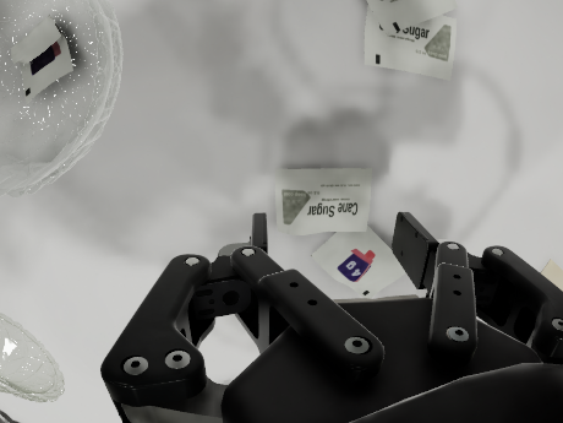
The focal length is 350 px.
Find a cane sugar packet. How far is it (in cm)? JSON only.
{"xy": [335, 190], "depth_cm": 19.0}
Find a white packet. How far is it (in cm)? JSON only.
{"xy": [357, 256], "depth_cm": 20.1}
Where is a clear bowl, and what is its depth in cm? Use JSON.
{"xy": [7, 156], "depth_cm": 16.3}
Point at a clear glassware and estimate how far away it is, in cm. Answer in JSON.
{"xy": [26, 375], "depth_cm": 24.0}
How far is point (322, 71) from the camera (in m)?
0.171
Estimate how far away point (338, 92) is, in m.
0.175
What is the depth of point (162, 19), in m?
0.161
